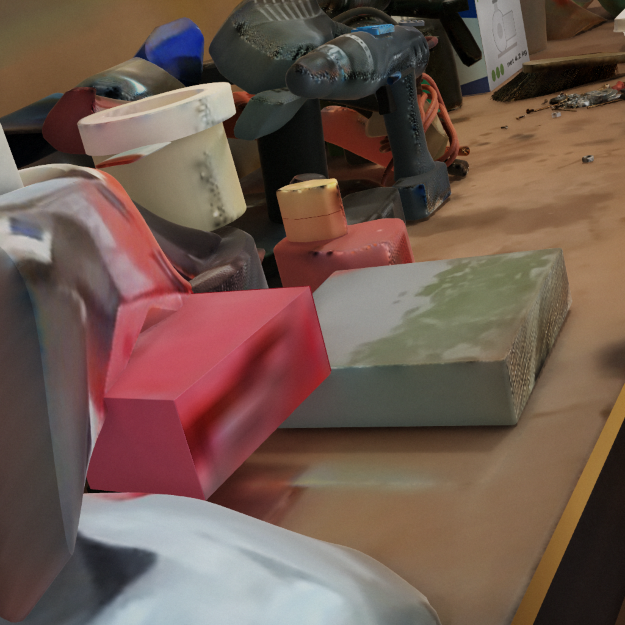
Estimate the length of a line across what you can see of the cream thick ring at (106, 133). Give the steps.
True span ≈ 11.6 cm
Edge pixels: (82, 141), (233, 98)
Apparent span = √((233 - 82)² + (141 - 98)²) = 157 px
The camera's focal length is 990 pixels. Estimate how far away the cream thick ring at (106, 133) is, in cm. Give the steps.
Depth = focal length × true span / apparent span = 990 × 11.6 / 157 = 73.1 cm
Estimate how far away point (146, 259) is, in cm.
59.5
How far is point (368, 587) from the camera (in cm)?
43.6
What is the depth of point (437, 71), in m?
1.481
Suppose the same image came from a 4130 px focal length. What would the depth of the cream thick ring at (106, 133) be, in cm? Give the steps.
Depth = focal length × true span / apparent span = 4130 × 11.6 / 157 = 305.1 cm
